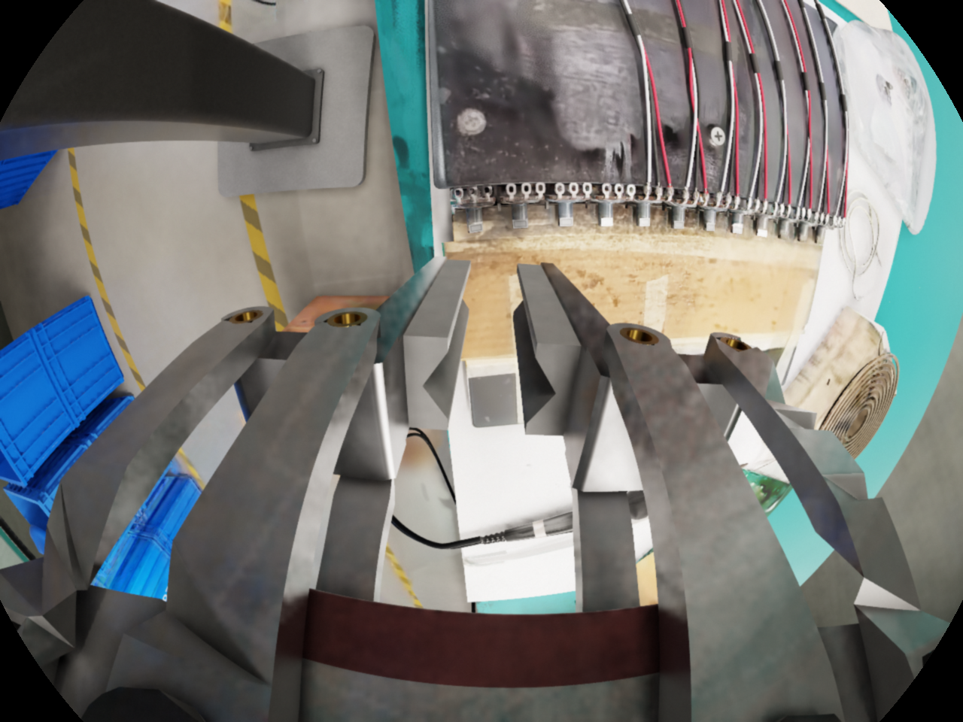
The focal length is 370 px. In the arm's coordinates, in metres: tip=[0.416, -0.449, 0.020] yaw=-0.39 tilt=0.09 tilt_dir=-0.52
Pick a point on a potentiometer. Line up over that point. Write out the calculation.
Potentiometer: at (478, 194)
Spot straight below the gripper: (485, 267)
Error right in the image ~ -0.005 m
Error up in the image ~ 0.029 m
Image right, in the arm's axes = (cos(yaw), sin(yaw)) = (cos(-0.39), sin(-0.39)) = (0.925, -0.380)
Image up, in the arm's axes = (-sin(yaw), cos(yaw)) = (0.380, 0.925)
Move = error right * image right + error up * image up = -0.005 * (0.925, -0.380) + 0.029 * (0.380, 0.925) = (0.006, 0.029) m
New position = tip + move = (0.416, -0.449) + (0.006, 0.029) = (0.422, -0.420) m
Distance to move = sqrt(0.006**2 + 0.029**2) = 0.030 m
Lined up already (within 0.02 m)? 0.030 >= 0.02, so no
